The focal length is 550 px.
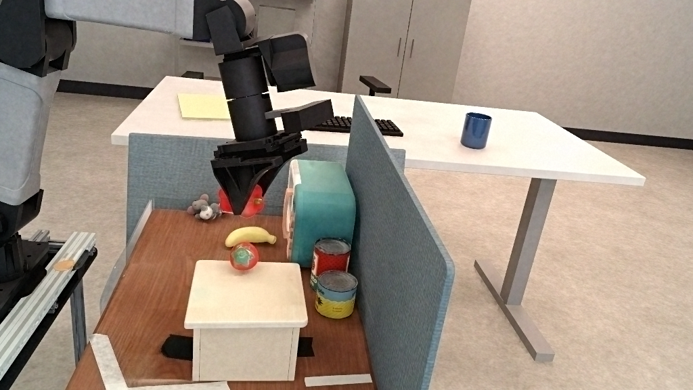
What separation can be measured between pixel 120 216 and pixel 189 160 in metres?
1.514

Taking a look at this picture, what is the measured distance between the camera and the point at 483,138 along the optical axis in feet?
5.414

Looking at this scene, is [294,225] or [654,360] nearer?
[294,225]

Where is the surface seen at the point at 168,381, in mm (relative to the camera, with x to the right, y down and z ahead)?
(-230, 241, 706)

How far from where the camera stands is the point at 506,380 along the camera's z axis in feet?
5.896

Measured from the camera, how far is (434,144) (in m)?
1.656

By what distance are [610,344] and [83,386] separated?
6.358ft

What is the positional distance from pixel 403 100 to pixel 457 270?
0.806 m

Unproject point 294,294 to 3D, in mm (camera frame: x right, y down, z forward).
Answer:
(-71, 136, 743)

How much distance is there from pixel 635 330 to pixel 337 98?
1.490 meters

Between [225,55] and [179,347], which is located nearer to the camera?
[225,55]

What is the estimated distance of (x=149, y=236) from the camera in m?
1.045

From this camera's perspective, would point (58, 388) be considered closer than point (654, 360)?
Yes

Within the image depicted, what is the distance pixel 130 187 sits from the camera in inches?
46.16

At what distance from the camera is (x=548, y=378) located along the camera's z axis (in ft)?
6.025

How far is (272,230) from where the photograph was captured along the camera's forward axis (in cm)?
113.2

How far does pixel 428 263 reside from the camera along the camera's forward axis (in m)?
0.568
